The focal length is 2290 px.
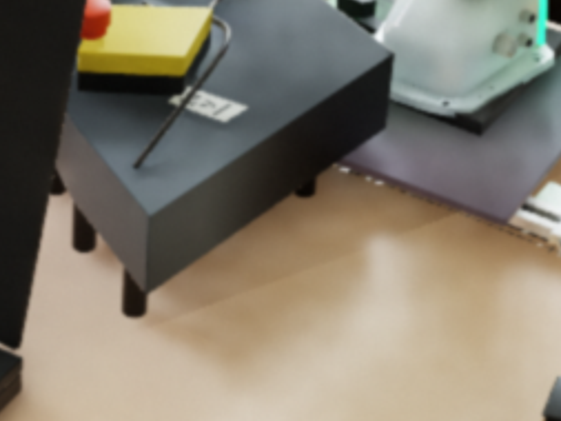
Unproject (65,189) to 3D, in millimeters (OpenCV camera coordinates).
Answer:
(-212, -21, 2252)

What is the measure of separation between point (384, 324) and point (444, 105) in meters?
0.30

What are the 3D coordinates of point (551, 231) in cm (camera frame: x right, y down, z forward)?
(26.1, 2.0, 221.2)

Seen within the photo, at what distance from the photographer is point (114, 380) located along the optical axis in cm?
203.9

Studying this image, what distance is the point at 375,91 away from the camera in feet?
7.30

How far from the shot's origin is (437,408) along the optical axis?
6.678ft

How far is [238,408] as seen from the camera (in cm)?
201.9

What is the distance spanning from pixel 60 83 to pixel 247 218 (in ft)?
0.97

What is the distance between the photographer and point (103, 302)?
2123mm

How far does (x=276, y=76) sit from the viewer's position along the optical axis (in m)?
2.18

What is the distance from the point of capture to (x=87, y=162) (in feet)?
6.85

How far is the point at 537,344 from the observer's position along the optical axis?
2.11 m

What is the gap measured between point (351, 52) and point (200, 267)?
10.12 inches

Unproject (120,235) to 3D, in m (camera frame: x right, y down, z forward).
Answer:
(-0.144, 0.023, 2.062)

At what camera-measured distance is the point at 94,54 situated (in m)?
2.11
